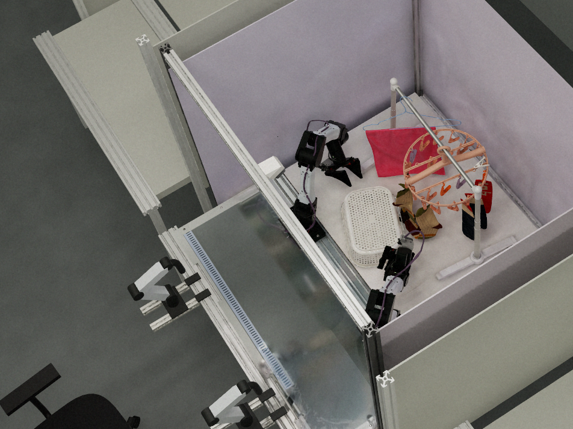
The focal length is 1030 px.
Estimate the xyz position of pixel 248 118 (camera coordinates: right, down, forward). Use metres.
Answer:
(-0.154, -0.388, 4.147)

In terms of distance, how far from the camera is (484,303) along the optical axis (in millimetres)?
3393

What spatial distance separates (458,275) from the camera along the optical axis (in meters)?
4.139

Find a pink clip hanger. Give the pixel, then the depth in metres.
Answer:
[431,169], 3.955 metres

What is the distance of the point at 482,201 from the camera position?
4.016 m

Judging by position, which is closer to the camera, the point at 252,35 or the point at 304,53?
the point at 252,35

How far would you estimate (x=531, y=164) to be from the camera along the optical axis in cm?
403.0

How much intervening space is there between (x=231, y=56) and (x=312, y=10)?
35.4 centimetres

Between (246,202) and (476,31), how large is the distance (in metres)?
1.243

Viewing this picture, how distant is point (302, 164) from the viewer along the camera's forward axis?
409.6cm

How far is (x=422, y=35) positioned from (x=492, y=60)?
548mm

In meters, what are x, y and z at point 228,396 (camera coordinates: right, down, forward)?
(-0.209, 0.657, 3.689)

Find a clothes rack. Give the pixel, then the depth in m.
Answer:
[476, 259], 4.135 m

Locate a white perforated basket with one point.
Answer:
(348, 235)

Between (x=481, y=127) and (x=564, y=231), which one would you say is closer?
(x=564, y=231)

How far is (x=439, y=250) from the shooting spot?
4207 millimetres

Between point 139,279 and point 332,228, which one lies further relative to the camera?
point 332,228

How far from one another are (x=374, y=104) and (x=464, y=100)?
0.448 metres

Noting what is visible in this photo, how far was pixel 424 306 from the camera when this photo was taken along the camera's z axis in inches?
122.79

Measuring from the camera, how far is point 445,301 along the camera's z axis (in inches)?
125.48
